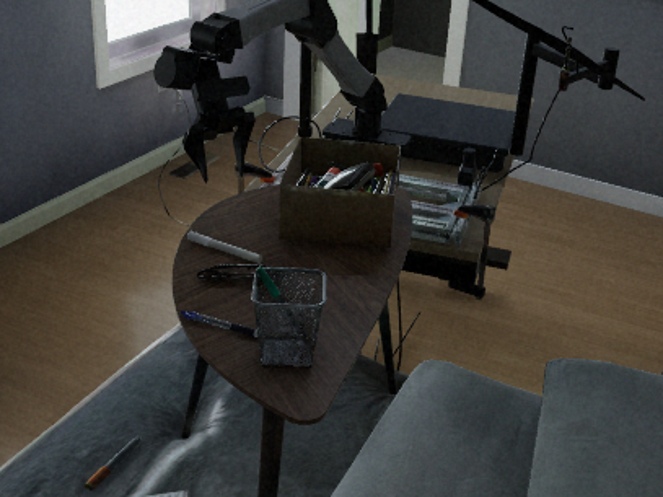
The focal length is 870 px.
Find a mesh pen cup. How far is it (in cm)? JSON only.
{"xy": [294, 354], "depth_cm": 118.6}
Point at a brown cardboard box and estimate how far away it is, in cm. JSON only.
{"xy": [323, 217], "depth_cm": 151.8}
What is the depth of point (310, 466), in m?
1.699
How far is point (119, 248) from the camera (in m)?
3.321
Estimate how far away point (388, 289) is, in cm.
141.6
